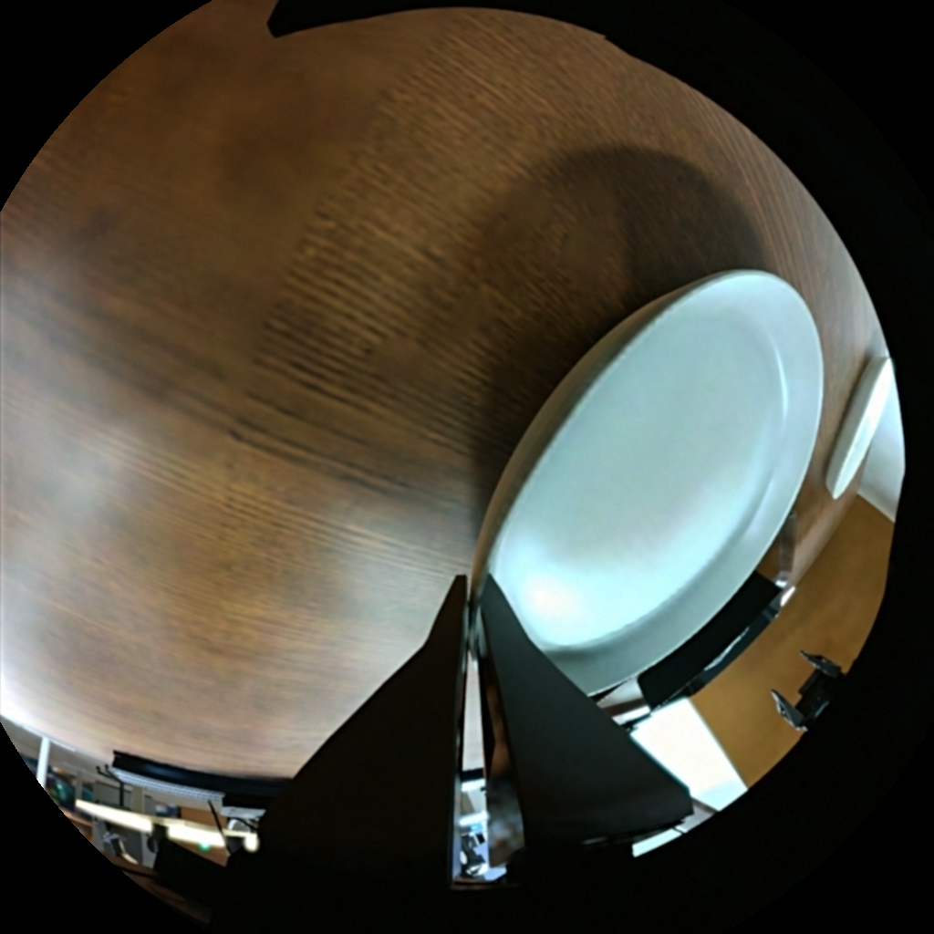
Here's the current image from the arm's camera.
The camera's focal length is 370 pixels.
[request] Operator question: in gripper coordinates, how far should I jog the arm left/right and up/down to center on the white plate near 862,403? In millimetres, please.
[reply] It's 382 millimetres to the right and 40 millimetres up.
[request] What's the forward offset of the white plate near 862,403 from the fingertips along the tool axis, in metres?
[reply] Still 0.132 metres.
